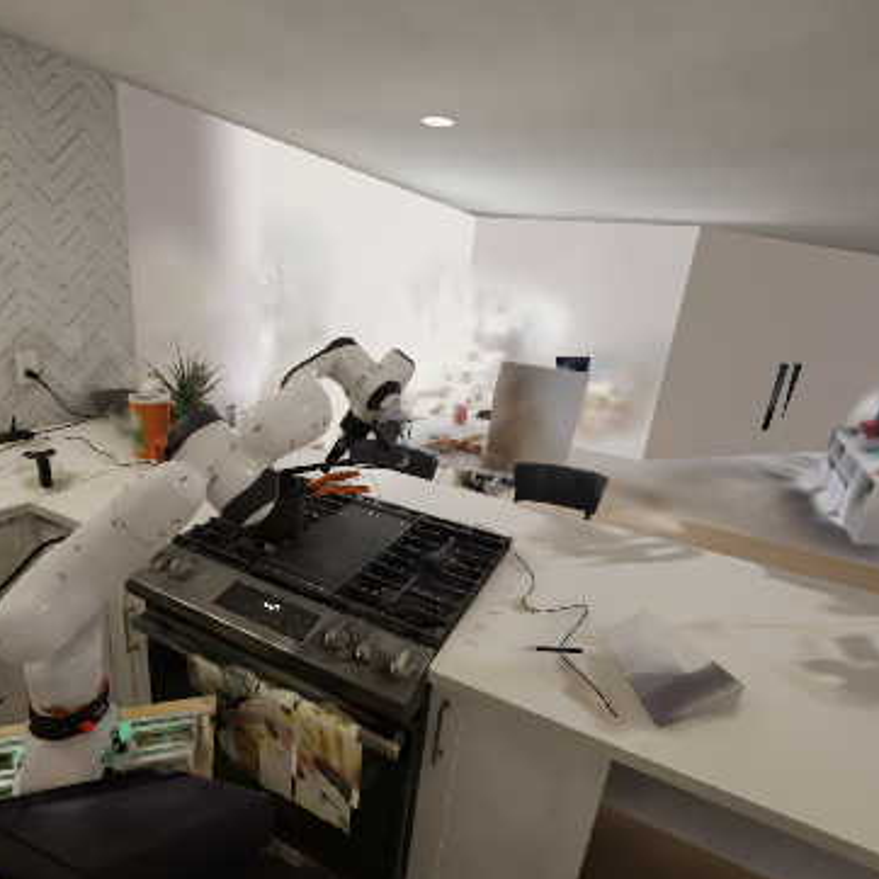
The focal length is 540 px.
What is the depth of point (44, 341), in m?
2.11
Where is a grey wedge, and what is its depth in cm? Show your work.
Position in the image: (644, 651)
Opposite edges: (642, 609), (706, 715)
Size in the image = √((706 − 642)² + (715 − 609)²) = 124 px
Physical size ≈ 26.3 cm
Distance = focal length × physical size ÷ size in the image = 540 × 26.3 ÷ 124 = 114.5 cm
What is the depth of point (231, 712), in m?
1.09
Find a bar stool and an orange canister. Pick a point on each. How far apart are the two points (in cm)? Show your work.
Bar stool: pixel (528, 486), depth ≈ 199.7 cm
Orange canister: pixel (154, 423), depth ≈ 191.1 cm
Difference across the image ≈ 137.1 cm
Depth difference = 199.7 − 191.1 = 8.6 cm
Total distance = √(difference across the image² + depth difference²) = √(137.1² + 8.6²) = 137.4 cm
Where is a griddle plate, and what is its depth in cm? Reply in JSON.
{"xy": [321, 547], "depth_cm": 140.0}
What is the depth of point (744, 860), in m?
1.65
